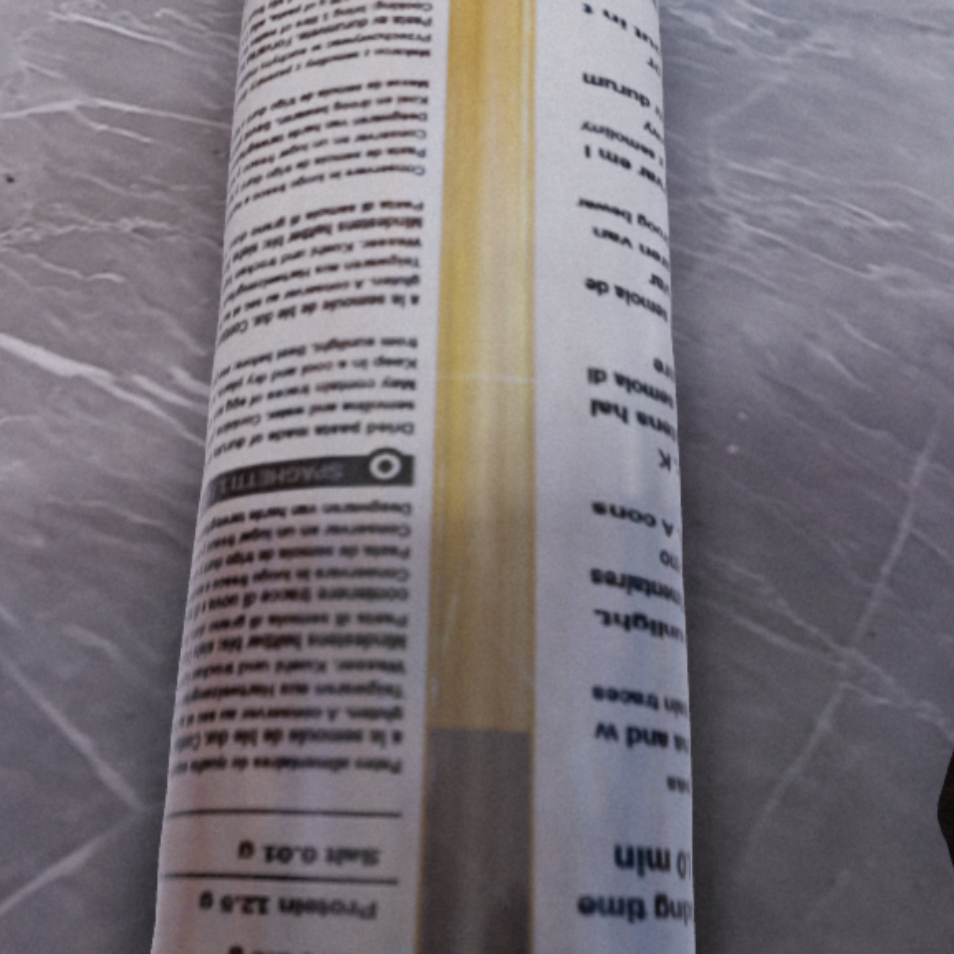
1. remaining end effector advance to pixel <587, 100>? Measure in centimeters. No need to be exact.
About 9 centimeters along the axis.
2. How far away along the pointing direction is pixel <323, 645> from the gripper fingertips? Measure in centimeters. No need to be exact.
3 centimeters forward.
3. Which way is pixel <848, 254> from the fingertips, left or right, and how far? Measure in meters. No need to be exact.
0.07 meters to the right.
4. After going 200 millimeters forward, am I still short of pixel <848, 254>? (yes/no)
No
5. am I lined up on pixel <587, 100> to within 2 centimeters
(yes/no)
No
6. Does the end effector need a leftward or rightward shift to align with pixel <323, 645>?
Left for pixel <323, 645>.
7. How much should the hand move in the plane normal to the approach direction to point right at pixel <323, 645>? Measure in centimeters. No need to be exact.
You'd move 1 centimeter to the left and 1 centimeter down.
